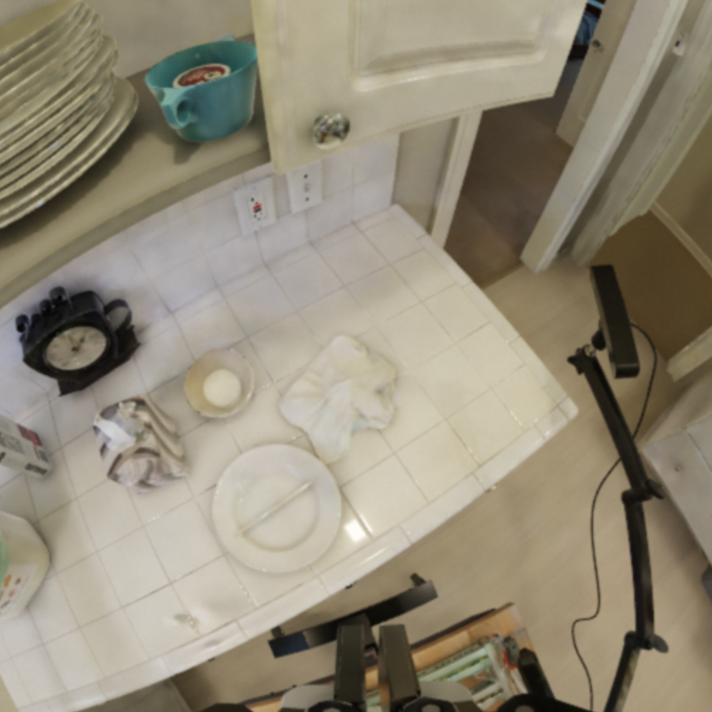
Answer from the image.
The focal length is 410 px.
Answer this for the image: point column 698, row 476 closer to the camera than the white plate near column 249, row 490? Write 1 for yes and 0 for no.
0
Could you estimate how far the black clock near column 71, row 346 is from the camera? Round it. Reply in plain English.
Its depth is about 24 inches.
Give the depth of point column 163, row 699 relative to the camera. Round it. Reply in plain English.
Point column 163, row 699 sits about 37 inches away.
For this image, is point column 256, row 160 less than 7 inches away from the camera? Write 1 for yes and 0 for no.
0
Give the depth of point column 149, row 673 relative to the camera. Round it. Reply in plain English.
Roughly 19 inches from the viewpoint.
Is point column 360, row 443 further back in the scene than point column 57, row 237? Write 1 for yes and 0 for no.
1
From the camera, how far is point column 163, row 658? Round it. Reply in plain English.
20 inches or so.
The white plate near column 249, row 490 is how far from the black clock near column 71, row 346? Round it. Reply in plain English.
That's roughly 16 inches.
